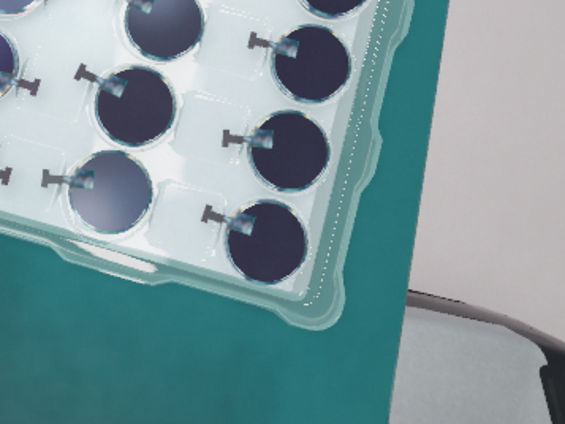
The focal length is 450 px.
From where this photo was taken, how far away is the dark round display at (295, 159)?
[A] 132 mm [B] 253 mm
B

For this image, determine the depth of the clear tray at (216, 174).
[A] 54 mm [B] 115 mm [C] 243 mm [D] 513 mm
C

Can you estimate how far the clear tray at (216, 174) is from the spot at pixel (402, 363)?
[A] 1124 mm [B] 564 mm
B

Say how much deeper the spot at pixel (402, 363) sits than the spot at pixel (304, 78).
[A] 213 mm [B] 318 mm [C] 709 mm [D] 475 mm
D

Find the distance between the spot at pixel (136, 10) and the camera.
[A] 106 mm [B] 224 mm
B

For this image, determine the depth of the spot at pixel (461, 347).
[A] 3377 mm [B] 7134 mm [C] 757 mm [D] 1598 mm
C

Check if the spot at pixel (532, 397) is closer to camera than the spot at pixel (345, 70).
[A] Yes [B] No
B

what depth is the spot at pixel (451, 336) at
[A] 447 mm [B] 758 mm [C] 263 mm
B

